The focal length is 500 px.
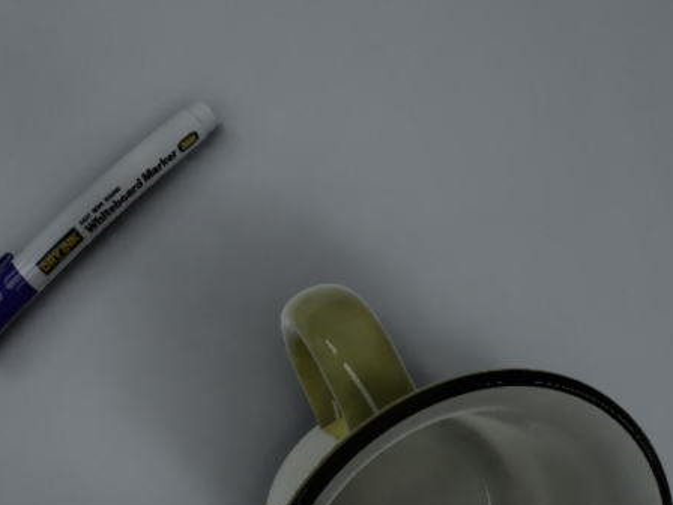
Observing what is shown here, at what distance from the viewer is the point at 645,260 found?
0.209 meters

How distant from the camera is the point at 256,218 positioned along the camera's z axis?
0.603ft

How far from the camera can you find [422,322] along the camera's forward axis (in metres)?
0.183

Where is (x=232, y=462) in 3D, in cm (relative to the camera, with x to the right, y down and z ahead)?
(-3.6, 7.2, 15.8)

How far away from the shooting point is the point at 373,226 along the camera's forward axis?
19.0 centimetres

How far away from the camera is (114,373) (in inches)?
6.29

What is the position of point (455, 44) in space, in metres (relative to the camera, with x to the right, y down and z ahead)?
(0.058, -0.102, 0.224)

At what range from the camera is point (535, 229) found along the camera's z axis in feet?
0.663

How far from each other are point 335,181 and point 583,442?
0.432ft

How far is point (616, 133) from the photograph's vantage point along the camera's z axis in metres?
0.228

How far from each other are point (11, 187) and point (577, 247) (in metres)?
0.244

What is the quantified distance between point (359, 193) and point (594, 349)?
121 mm

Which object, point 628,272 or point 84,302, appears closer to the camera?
point 84,302

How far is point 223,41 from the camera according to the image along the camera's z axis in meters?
0.204

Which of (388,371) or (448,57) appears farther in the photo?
(448,57)

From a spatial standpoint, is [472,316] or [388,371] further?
[472,316]

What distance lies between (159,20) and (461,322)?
0.188 meters
